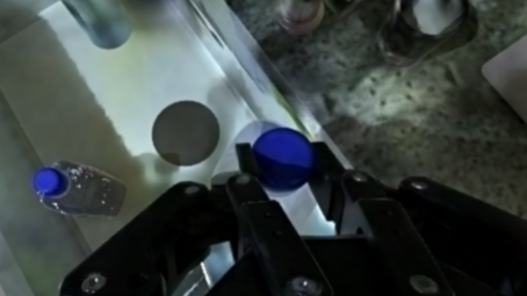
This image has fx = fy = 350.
(1) Is the water bottle at (89, 189) inside 10 cm of the manipulator's finger tips?
A) Yes
B) No
Solution: B
